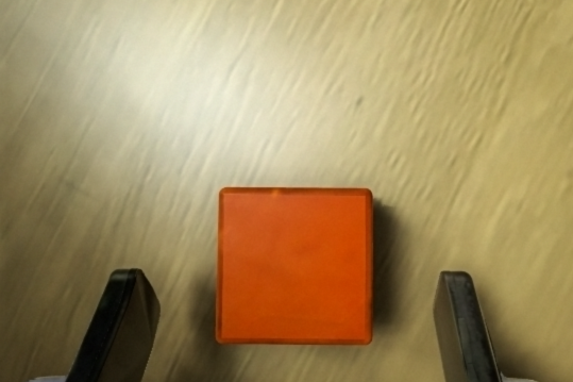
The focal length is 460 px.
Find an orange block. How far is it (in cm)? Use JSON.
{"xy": [319, 273], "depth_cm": 11.4}
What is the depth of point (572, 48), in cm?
15.7
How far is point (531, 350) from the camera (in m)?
0.151
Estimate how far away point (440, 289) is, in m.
0.119
